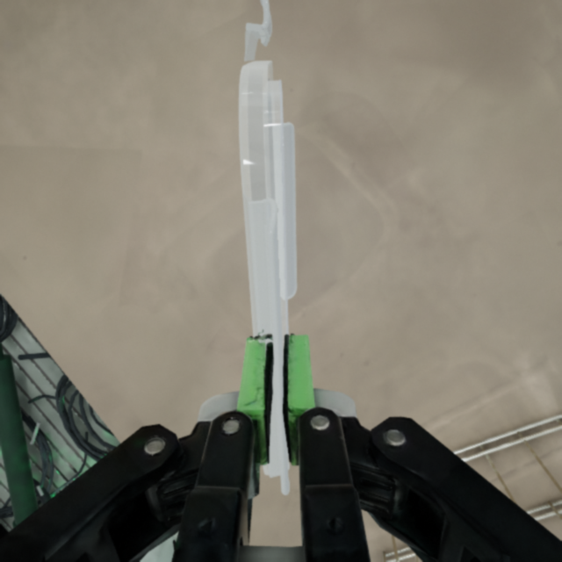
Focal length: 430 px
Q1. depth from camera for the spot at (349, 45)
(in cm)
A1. It's about 37.3 cm away.

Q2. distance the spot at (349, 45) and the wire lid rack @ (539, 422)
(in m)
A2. Around 0.400 m, point to point.

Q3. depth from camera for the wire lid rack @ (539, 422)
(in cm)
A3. 41.8 cm.

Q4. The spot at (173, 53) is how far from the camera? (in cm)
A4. Depth: 39.5 cm.

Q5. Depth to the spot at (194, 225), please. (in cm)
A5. Depth: 42.7 cm.

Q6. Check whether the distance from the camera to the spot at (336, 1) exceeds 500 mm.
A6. nope

